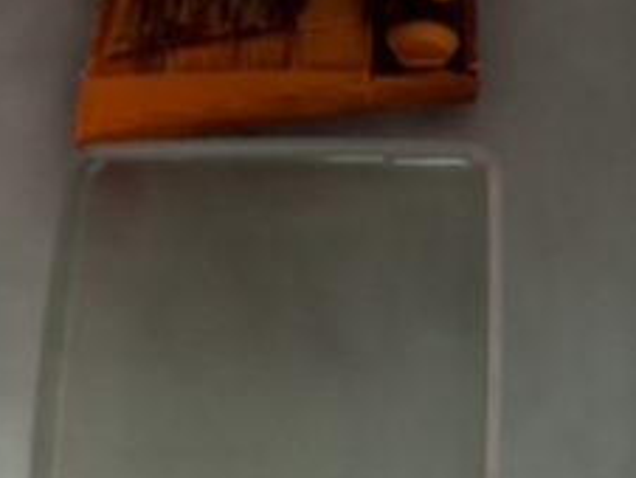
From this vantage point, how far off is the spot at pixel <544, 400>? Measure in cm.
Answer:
13.3
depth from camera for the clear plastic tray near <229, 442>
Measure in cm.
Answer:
13.5
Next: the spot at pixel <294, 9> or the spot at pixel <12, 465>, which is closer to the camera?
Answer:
spot at pixel <12, 465>
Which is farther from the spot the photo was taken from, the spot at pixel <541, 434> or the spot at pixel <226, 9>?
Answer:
spot at pixel <226, 9>
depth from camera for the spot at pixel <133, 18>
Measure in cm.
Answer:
16.0
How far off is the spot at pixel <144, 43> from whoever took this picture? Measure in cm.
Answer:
16.3
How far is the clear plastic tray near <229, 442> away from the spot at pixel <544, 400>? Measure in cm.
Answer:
6.1
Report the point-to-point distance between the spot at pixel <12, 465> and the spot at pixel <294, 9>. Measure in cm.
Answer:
11.7
